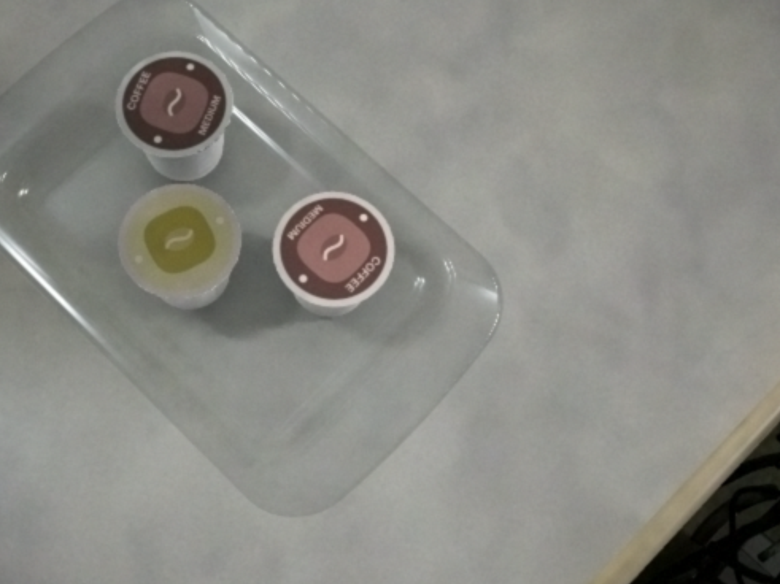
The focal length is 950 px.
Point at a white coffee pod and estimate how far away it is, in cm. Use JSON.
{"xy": [188, 257], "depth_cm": 38.9}
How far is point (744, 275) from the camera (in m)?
0.45
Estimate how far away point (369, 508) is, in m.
0.41
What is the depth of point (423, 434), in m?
0.42
